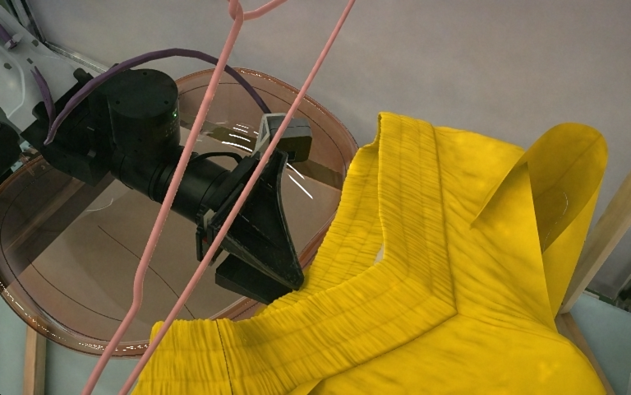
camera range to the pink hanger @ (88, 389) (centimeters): 25.8
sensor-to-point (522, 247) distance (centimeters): 42.1
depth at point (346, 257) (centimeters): 46.9
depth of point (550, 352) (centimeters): 30.6
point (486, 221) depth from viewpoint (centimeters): 43.7
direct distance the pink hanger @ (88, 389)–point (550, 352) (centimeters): 23.1
